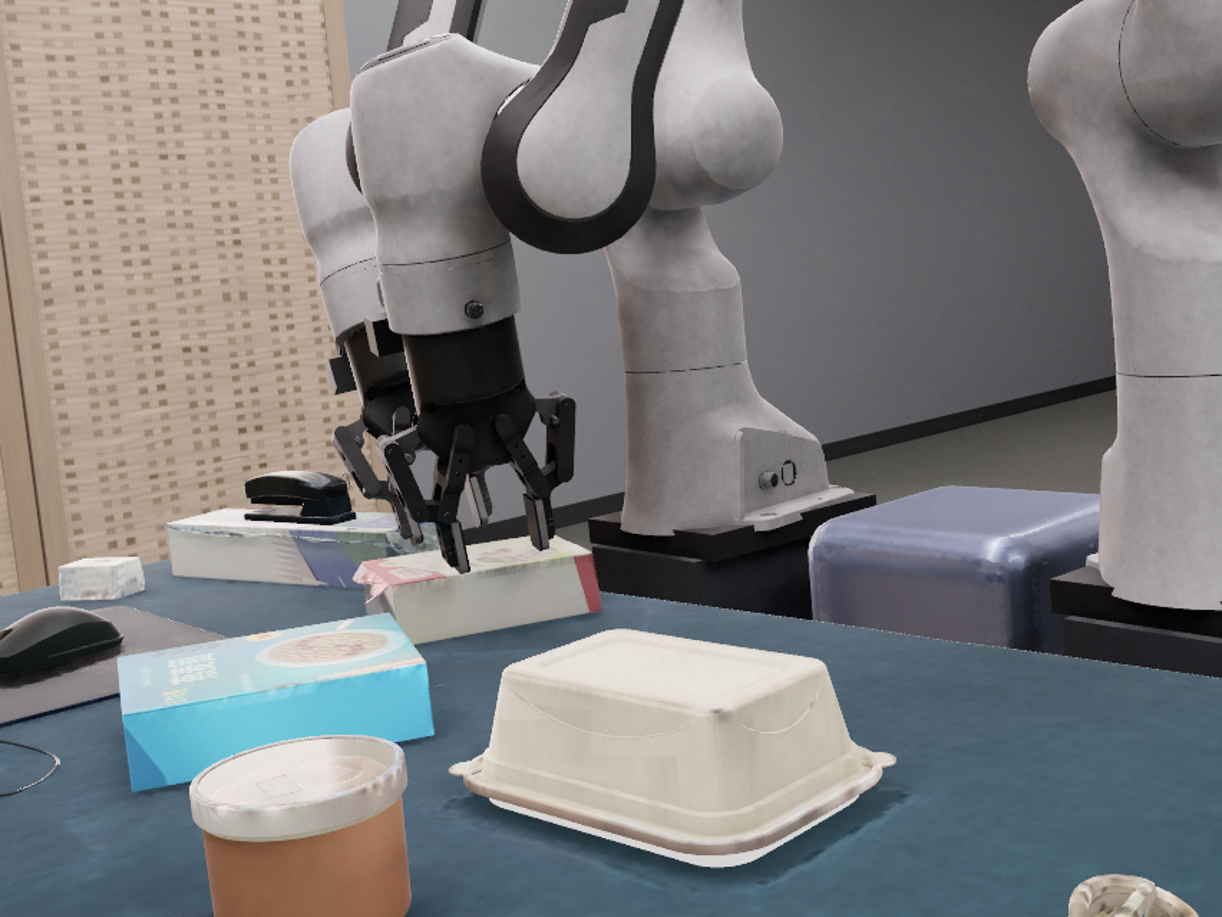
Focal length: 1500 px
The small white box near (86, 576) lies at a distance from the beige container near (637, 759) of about 0.805 m.
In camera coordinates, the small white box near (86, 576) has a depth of 1.297 m.
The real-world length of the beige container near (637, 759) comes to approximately 0.176 m.
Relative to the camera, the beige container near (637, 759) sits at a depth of 0.650 m.
